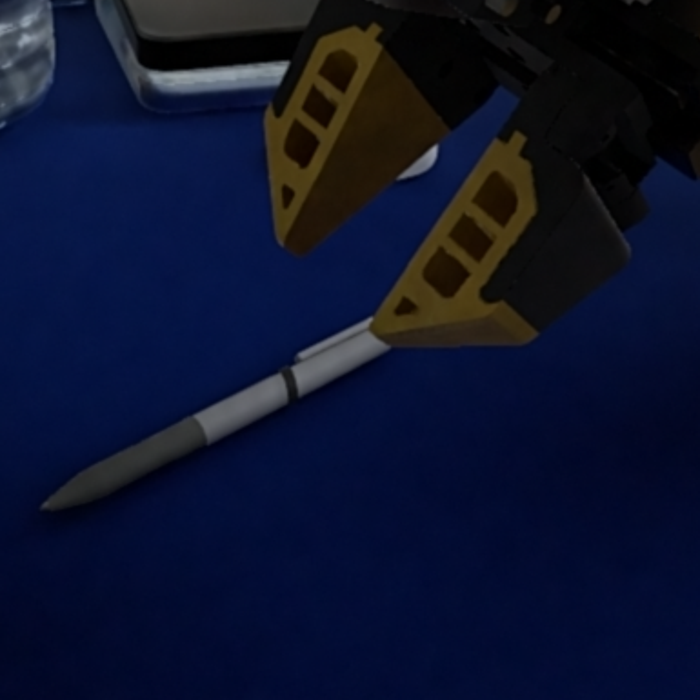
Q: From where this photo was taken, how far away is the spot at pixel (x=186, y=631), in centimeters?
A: 30 centimetres
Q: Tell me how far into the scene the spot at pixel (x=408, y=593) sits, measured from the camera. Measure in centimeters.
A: 31 centimetres
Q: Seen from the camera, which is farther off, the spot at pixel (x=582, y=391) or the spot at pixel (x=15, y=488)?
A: the spot at pixel (x=582, y=391)
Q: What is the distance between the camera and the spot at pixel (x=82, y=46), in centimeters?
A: 61 centimetres
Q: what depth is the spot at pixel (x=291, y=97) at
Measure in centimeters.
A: 30 centimetres
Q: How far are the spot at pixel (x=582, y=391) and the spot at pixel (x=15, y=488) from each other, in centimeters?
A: 19 centimetres
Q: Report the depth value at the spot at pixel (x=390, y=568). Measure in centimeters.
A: 32 centimetres
